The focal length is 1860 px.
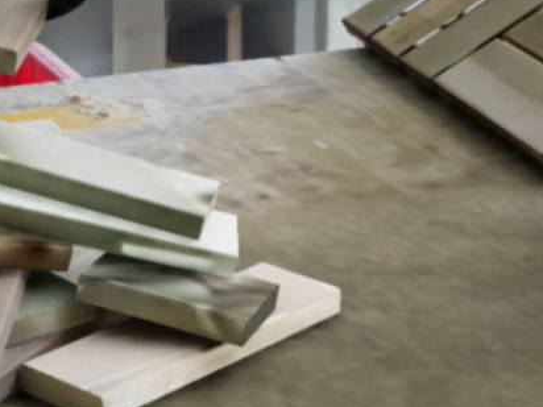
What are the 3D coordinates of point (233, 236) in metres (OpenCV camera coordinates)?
(-0.016, 0.014, 0.811)

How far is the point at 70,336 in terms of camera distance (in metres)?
0.791

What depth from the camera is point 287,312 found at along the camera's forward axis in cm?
80.5

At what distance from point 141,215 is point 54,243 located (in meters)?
0.038

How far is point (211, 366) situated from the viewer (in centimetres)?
77.3

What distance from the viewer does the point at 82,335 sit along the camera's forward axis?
800 mm

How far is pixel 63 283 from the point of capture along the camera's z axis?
31.51 inches

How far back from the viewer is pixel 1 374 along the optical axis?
2.451ft

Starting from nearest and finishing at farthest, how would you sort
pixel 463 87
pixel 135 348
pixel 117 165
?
pixel 135 348 < pixel 117 165 < pixel 463 87

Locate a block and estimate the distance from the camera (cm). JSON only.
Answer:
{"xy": [25, 148], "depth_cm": 81.0}

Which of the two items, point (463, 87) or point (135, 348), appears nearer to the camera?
point (135, 348)

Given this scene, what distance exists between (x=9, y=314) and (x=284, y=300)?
0.424 feet

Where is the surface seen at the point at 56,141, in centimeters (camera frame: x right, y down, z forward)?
(-9.5, -2.7, 82.8)

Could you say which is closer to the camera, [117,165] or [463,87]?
[117,165]

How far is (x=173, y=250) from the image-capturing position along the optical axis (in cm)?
79.1

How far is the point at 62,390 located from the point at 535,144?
36.3 cm

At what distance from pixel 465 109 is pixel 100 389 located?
418 millimetres

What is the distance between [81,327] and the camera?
798mm
